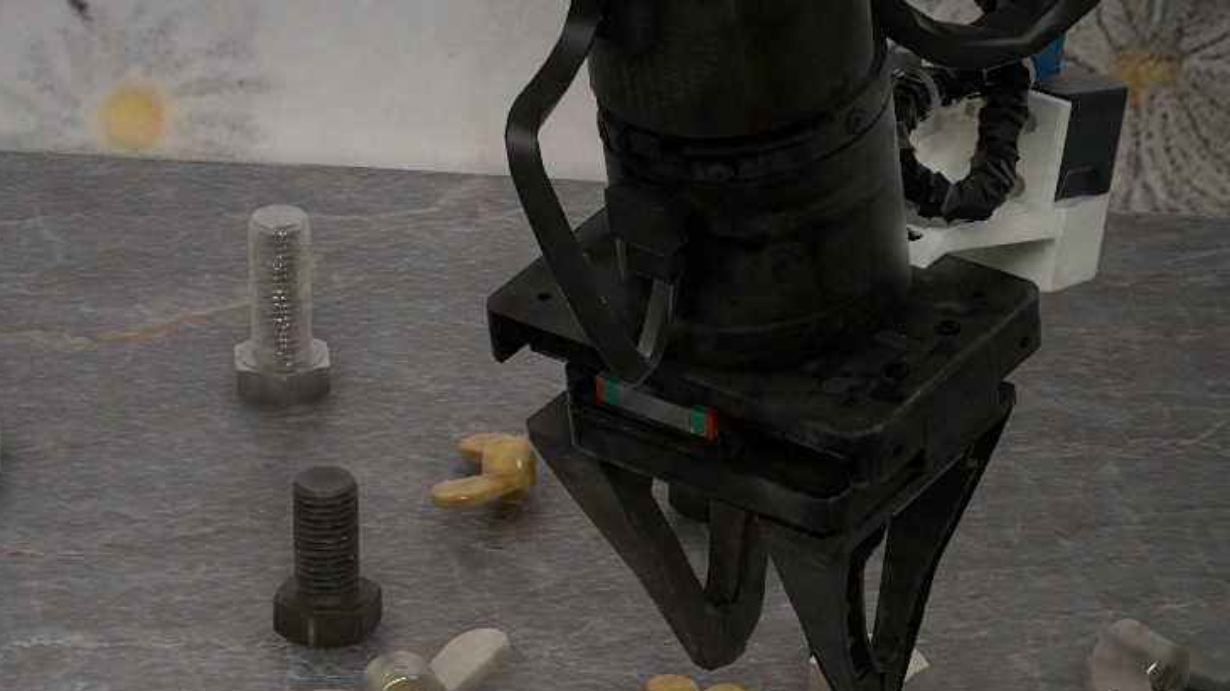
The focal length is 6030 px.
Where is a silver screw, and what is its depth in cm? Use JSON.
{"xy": [282, 366], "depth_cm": 155.7}
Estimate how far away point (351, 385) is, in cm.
157.0
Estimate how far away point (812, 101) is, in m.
1.205
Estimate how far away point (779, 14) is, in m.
1.191
